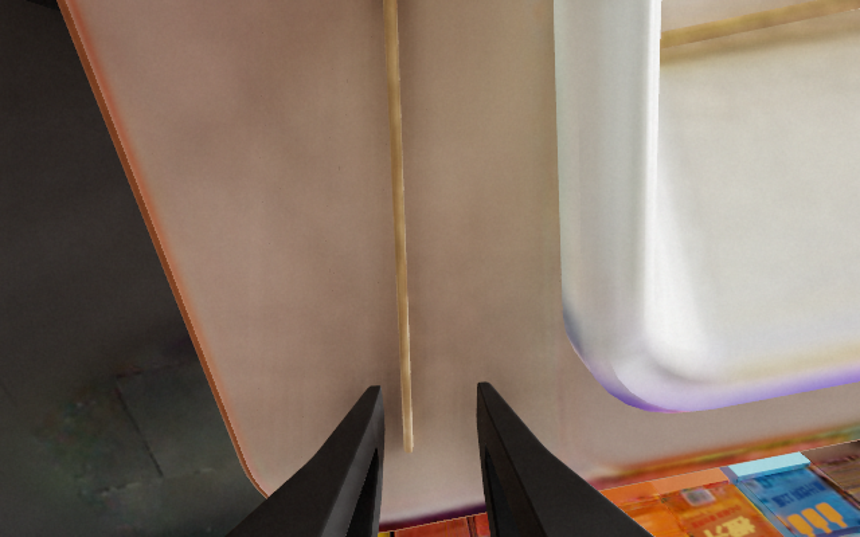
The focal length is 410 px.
Is the spot at pixel x=727, y=7 left or right of the robot hand?
right
left shift needed to align gripper with the spot at pixel x=754, y=8?
no
Compute the displacement from the fingertips to the wooden skewer at pixel x=390, y=4 in the end-effector frame. (Unit: mm) Just the number. Count right and down and forward as positive.
(-8, -90, +17)
How far from the tips of my gripper is the spot at pixel x=403, y=408, in mm? Just the number.
14
